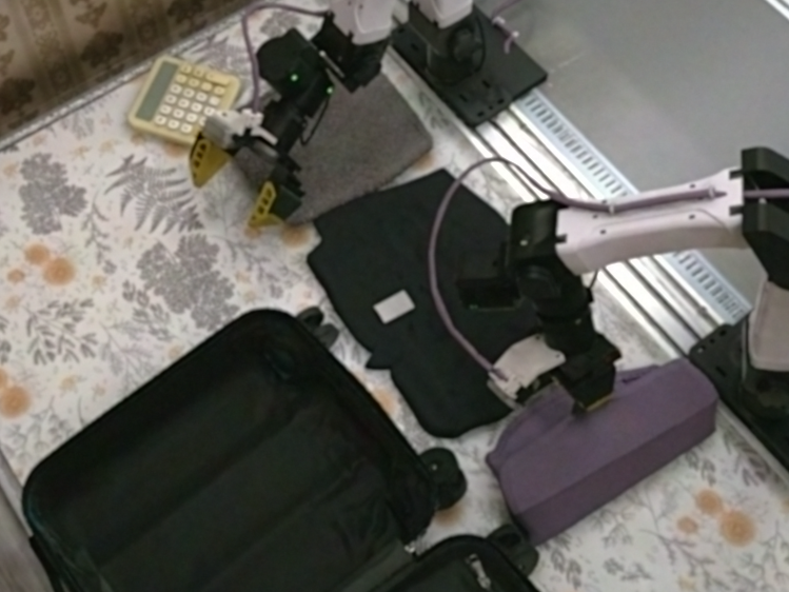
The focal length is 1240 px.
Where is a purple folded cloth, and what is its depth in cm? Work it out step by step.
Pixel: (632, 428)
Edge pixels: (503, 497), (698, 370)
Apparent size = √((698 − 503)² + (497 − 370)²) = 233 px
Physical size ≈ 26.8 cm
Distance = focal length × physical size / apparent size = 1240 × 26.8 / 233 = 142.6 cm
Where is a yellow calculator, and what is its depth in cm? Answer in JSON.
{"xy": [161, 115], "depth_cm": 168.8}
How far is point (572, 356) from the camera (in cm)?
130.6
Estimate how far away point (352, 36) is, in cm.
147.5
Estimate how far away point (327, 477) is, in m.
1.39
